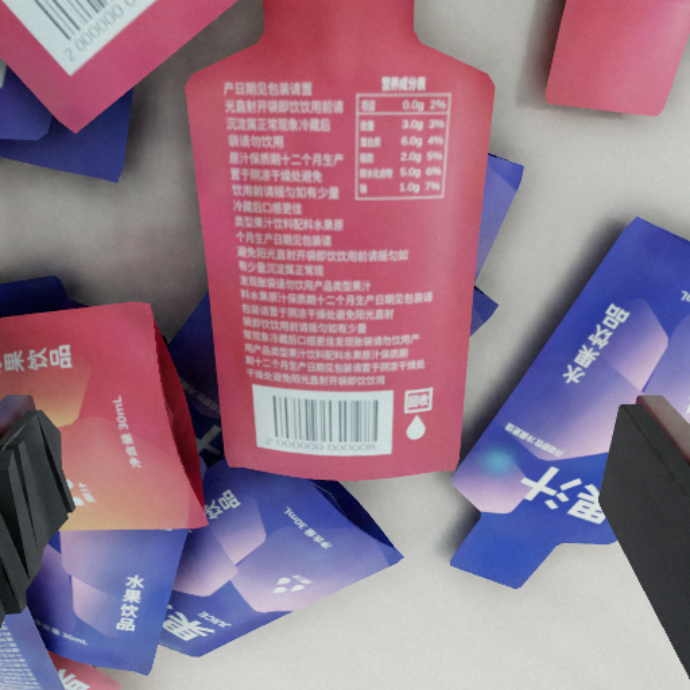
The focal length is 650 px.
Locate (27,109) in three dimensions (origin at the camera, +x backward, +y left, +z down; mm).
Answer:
(-145, 71, -52)

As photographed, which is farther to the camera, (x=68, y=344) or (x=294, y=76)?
(x=68, y=344)

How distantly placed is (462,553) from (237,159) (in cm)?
15.9

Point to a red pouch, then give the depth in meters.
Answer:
(382, 256), 0.149 meters

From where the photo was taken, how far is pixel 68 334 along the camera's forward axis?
16.4 cm

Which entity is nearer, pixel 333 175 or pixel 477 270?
pixel 333 175

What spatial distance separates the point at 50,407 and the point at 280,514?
71 millimetres

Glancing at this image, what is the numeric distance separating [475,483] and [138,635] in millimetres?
124

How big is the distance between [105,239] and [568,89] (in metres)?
0.131

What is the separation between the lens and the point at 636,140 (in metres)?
0.171

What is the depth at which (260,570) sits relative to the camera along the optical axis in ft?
0.680

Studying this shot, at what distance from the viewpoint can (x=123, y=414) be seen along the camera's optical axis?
0.163 metres

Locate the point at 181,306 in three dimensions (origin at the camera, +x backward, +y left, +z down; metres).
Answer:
(-0.196, 0.049, -0.012)

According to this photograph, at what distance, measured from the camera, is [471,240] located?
5.95 inches

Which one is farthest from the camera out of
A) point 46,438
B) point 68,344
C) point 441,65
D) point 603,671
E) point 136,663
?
point 603,671

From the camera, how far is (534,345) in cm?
20.0

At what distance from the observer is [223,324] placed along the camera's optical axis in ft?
0.532

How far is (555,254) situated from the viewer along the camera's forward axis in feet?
0.611
